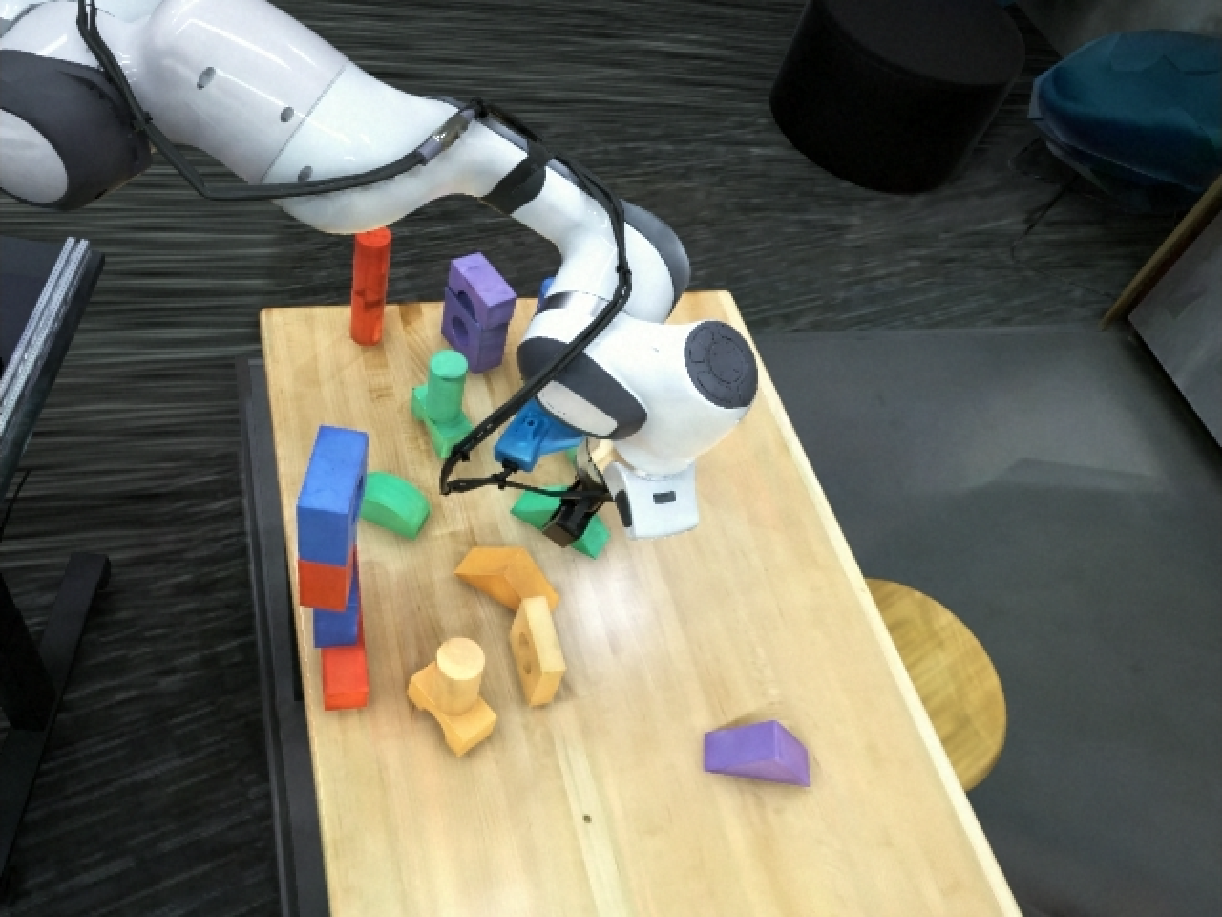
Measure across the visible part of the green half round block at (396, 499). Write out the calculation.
Physical size ≈ 5.1 cm
Edges: (385, 527), (404, 480)
Size in pixels = √((404 − 385)² + (527 − 480)²) = 51 px
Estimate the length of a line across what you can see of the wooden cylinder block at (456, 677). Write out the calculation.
Physical size ≈ 3.9 cm
Edges: (433, 674), (480, 680)
Size in pixels = √((480 − 433)² + (680 − 674)²) = 47 px
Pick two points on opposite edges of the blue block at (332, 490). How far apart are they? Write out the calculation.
Physical size ≈ 10.5 cm
Edges: (316, 563), (346, 428)
Size in pixels = √((346 − 316)² + (563 − 428)²) = 138 px
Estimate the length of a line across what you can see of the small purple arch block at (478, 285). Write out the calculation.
Physical size ≈ 8.5 cm
Edges: (457, 259), (507, 320)
Size in pixels = √((507 − 457)² + (320 − 259)²) = 79 px
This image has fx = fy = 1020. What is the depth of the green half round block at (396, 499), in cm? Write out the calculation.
Distance from the camera = focal length × physical size ÷ size in pixels = 1020 × 5.1 ÷ 51 = 102.0 cm
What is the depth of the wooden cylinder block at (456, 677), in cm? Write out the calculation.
Distance from the camera = focal length × physical size ÷ size in pixels = 1020 × 3.9 ÷ 47 = 84.6 cm
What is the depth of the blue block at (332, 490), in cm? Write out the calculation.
Distance from the camera = focal length × physical size ÷ size in pixels = 1020 × 10.5 ÷ 138 = 77.6 cm
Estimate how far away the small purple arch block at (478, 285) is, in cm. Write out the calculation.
Distance from the camera = focal length × physical size ÷ size in pixels = 1020 × 8.5 ÷ 79 = 109.7 cm
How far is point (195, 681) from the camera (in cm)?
185.9
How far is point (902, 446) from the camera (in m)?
2.640
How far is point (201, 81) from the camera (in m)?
0.645
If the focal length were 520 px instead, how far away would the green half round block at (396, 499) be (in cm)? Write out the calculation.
Distance from the camera = focal length × physical size ÷ size in pixels = 520 × 5.1 ÷ 51 = 52.0 cm
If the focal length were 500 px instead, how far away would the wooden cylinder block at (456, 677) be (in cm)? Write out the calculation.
Distance from the camera = focal length × physical size ÷ size in pixels = 500 × 3.9 ÷ 47 = 41.5 cm
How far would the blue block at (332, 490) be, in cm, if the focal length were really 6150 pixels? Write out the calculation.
Distance from the camera = focal length × physical size ÷ size in pixels = 6150 × 10.5 ÷ 138 = 467.9 cm
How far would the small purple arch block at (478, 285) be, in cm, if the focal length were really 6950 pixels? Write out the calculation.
Distance from the camera = focal length × physical size ÷ size in pixels = 6950 × 8.5 ÷ 79 = 747.8 cm
